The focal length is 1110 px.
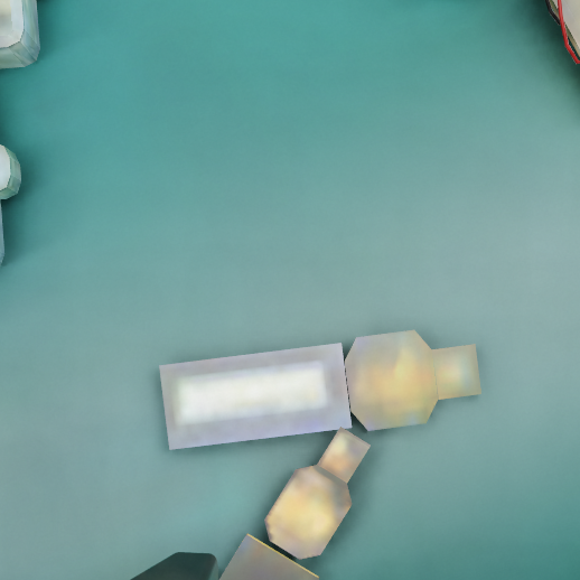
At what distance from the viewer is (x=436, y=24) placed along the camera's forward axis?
159mm

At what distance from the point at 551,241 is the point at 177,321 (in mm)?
54

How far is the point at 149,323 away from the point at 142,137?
1.04 inches

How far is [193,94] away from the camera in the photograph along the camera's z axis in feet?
0.52

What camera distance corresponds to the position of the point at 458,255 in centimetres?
15.6

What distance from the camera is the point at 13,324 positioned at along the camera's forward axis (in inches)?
6.21

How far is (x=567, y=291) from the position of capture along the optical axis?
156 millimetres

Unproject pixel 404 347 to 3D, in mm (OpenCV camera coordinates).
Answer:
(16, 8, 154)

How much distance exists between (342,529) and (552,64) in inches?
2.81

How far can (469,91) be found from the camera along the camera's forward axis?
15.8 cm

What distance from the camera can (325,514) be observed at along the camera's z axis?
0.497 feet

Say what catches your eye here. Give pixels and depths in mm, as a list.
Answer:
- small flat display [375,381]: 154 mm

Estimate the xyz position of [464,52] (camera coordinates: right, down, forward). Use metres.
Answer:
(0.024, -0.033, 0.159)

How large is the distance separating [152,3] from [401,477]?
0.08 m

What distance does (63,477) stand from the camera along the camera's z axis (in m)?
0.16
